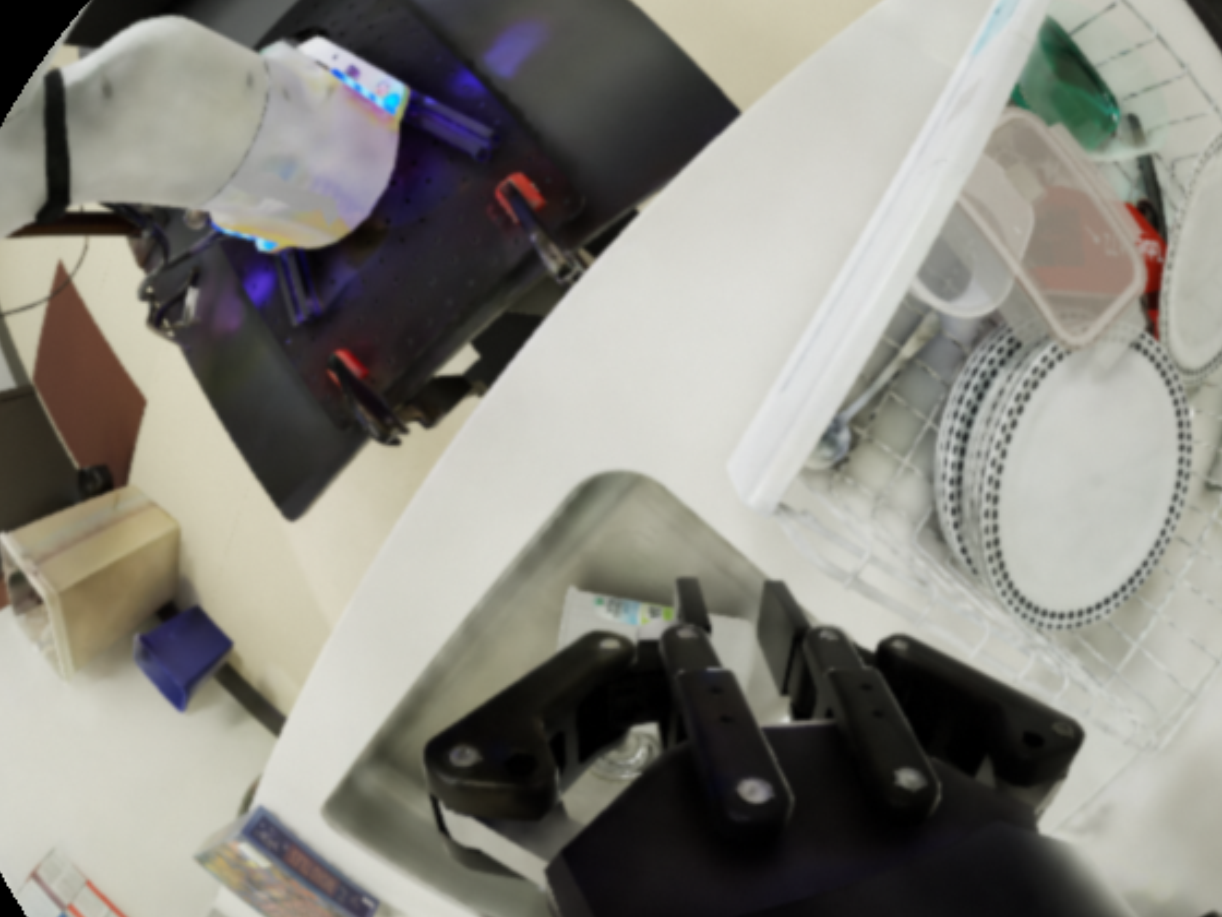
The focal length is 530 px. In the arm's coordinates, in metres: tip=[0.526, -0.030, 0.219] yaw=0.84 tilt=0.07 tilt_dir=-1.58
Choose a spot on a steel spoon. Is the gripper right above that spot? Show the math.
Steel spoon: at (832, 444)
Going straight down, the gripper lands at: (698, 455)
Gap right in the picture: about 0.099 m
Gap up in the picture: about 0.019 m
Picture right, in the arm's axes = (cos(yaw), sin(yaw)) = (cos(0.84), sin(0.84)) = (0.667, 0.745)
Picture up, in the arm's axes = (-sin(yaw), cos(yaw)) = (-0.745, 0.667)
Move = gap right * picture right + gap up * picture up = 0.099 * (0.667, 0.745) + 0.019 * (-0.745, 0.667) = (0.052, 0.086) m
Target = tip + move = (0.526, -0.030) + (0.052, 0.086) = (0.578, 0.056) m
Length of the move = sqrt(0.052^2 + 0.086^2) = 0.100 m
Lined up (within 0.02 m)? 0.100 >= 0.02, so no
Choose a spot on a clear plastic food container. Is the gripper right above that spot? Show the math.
Clear plastic food container: at (1037, 177)
Going straight down, the gripper lands at: (698, 455)
Gap right in the picture: about 0.230 m
Gap up in the picture: about 0.247 m
Picture right, in the arm's axes = (cos(yaw), sin(yaw)) = (cos(0.84), sin(0.84)) = (0.667, 0.745)
Picture up, in the arm's axes = (-sin(yaw), cos(yaw)) = (-0.745, 0.667)
Move = gap right * picture right + gap up * picture up = 0.230 * (0.667, 0.745) + 0.247 * (-0.745, 0.667) = (-0.031, 0.336) m
Target = tip + move = (0.526, -0.030) + (-0.031, 0.336) = (0.495, 0.306) m
Length of the move = sqrt((-0.031)^2 + 0.336^2) = 0.337 m
Lined up (within 0.02 m)? 0.337 >= 0.02, so no
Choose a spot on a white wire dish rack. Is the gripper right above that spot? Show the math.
White wire dish rack: at (897, 249)
Going straight down, the gripper lands at: (698, 455)
Gap right in the picture: about 0.084 m
Gap up in the picture: about 0.143 m
Picture right, in the arm's axes = (cos(yaw), sin(yaw)) = (cos(0.84), sin(0.84)) = (0.667, 0.745)
Picture up, in the arm's axes = (-sin(yaw), cos(yaw)) = (-0.745, 0.667)
Move = gap right * picture right + gap up * picture up = 0.084 * (0.667, 0.745) + 0.143 * (-0.745, 0.667) = (-0.051, 0.158) m
Target = tip + move = (0.526, -0.030) + (-0.051, 0.158) = (0.475, 0.128) m
Length of the move = sqrt((-0.051)^2 + 0.158^2) = 0.166 m
Lined up (within 0.02 m)? 0.166 >= 0.02, so no
